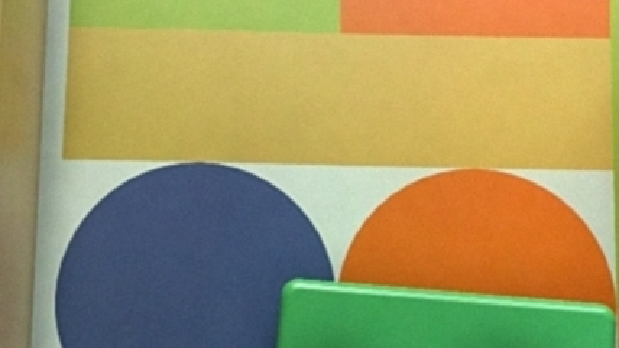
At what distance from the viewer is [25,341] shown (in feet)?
0.450

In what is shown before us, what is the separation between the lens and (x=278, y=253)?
0.466 ft

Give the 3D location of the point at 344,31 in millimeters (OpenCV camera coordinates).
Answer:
(4, -16, 146)

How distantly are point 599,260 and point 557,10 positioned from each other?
0.093ft

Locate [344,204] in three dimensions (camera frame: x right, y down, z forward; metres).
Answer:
(0.004, 0.003, 0.143)

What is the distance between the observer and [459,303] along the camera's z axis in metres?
0.112

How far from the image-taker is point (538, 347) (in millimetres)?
112

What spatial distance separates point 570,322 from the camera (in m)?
0.112

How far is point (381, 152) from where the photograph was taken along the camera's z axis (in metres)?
0.144

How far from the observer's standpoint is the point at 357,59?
145mm

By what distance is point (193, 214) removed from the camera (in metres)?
0.143

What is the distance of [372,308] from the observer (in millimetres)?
112

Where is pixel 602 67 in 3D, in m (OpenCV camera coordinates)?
(0.033, -0.012, 0.146)
